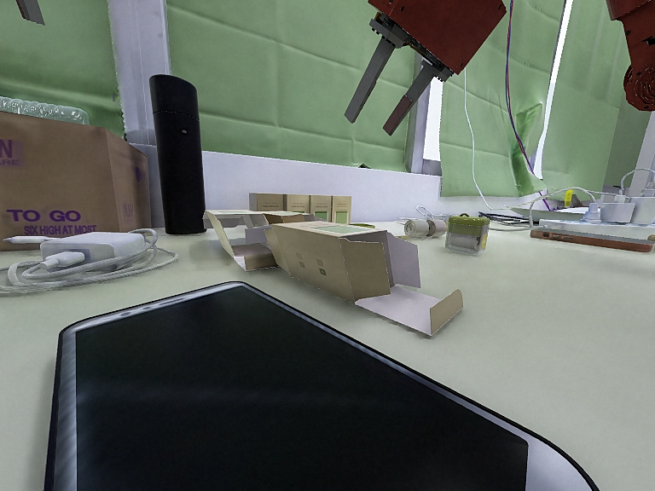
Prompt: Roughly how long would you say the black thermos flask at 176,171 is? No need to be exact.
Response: 17 centimetres.

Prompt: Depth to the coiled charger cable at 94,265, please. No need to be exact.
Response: 17 centimetres.

